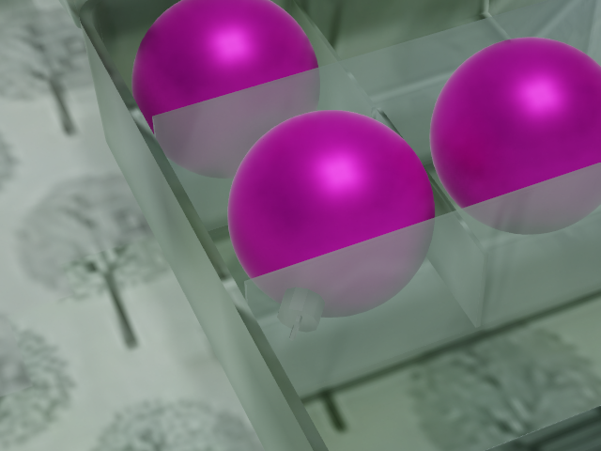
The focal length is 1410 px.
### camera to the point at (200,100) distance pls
Roughly 39.0 centimeters from the viewpoint.

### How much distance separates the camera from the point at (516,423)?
36.4 centimeters or so.

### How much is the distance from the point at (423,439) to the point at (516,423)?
Looks like 2.5 centimeters.

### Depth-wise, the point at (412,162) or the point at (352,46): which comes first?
The closer one is the point at (412,162).

